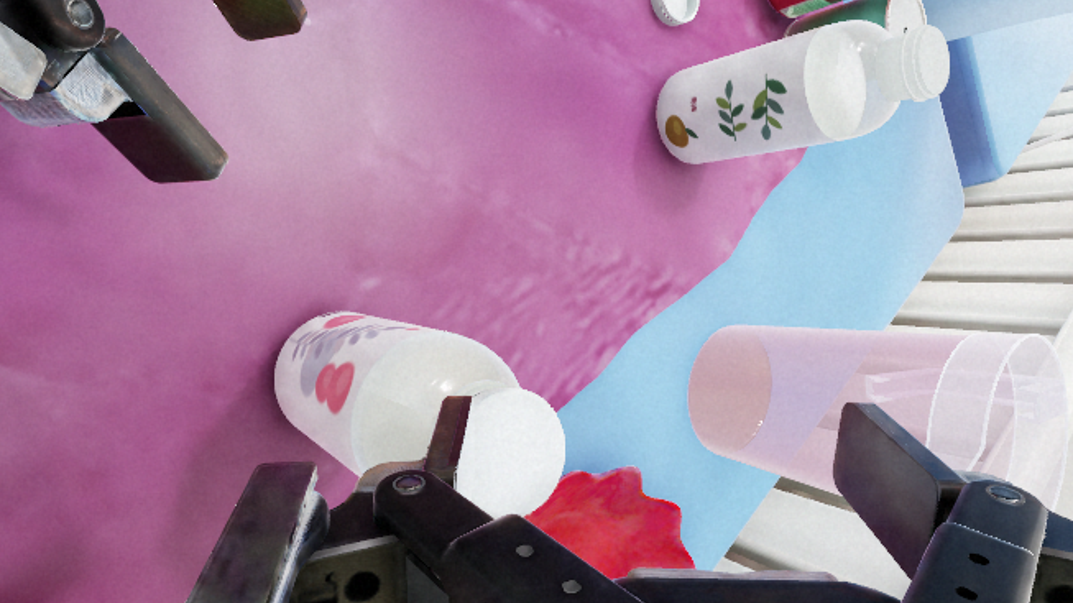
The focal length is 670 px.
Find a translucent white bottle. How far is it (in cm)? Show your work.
Location: (781, 81)
Opposite edges: (790, 36), (817, 144)
Size in the image = √((817 - 790)² + (144 - 36)²) = 111 px
Real size ≈ 6.6 cm
Depth = focal length · real size / size in the image = 670 · 6.6 / 111 = 39.8 cm
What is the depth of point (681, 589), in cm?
9.2
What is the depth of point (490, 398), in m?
0.199
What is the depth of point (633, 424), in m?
0.477
